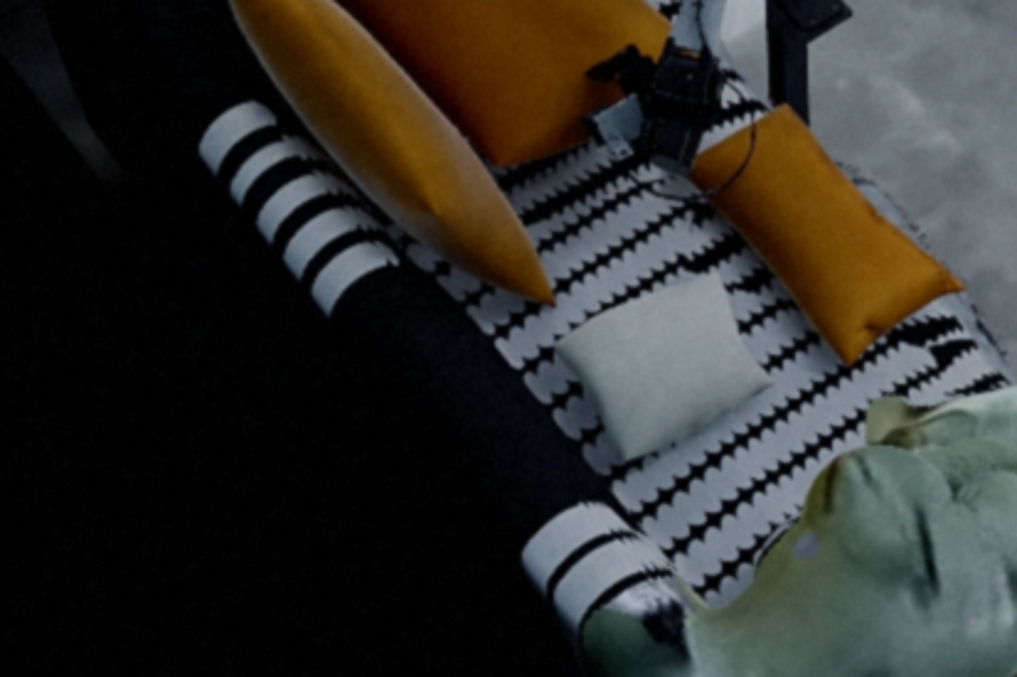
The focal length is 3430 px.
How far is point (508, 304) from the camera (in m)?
4.59
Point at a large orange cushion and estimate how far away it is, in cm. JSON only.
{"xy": [412, 161], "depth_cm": 426.5}
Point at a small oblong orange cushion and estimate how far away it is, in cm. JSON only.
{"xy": [801, 190], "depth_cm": 452.2}
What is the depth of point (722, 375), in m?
4.40
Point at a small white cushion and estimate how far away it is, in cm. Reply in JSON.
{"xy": [675, 350], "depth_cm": 441.7}
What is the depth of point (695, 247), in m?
4.60
